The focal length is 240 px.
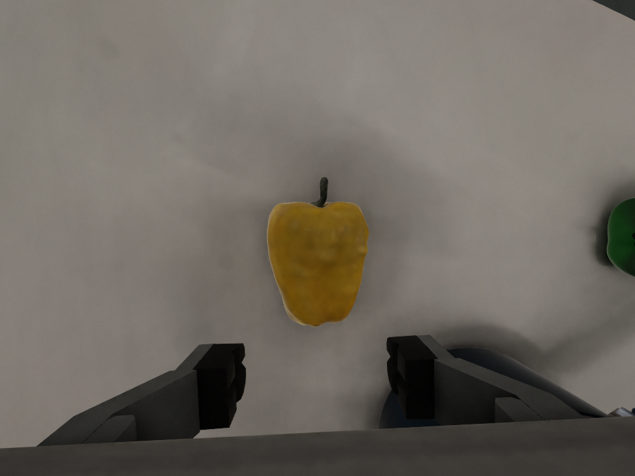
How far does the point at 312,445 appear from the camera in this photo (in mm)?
34

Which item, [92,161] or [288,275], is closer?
[288,275]

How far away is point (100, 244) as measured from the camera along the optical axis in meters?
0.210

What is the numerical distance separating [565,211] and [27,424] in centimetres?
52.6

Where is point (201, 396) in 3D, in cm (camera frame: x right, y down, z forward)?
(-3.3, 4.5, 6.8)

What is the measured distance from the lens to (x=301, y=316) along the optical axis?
0.162m

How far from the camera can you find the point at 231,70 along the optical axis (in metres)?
0.201

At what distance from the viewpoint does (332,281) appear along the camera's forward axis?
0.510 ft

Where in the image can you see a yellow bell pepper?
(327, 263)

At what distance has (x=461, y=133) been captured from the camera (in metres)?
0.208

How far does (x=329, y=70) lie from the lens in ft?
0.664

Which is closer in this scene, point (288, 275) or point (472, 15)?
point (288, 275)

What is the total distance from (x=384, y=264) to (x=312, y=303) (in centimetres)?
8.7

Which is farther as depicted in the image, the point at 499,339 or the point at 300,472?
the point at 499,339

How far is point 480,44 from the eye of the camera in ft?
0.665

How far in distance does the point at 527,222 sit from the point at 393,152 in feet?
0.455

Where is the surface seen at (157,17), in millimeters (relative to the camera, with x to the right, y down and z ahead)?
(-135, -187, 197)

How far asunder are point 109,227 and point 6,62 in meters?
0.161
